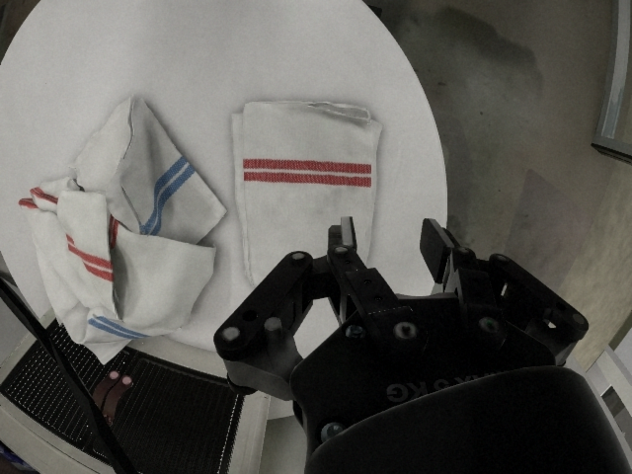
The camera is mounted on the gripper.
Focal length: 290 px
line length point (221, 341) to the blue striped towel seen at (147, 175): 26.5 cm
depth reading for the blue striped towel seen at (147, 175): 26.7 cm
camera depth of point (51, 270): 30.4 cm
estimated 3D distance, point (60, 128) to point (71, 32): 14.3 cm
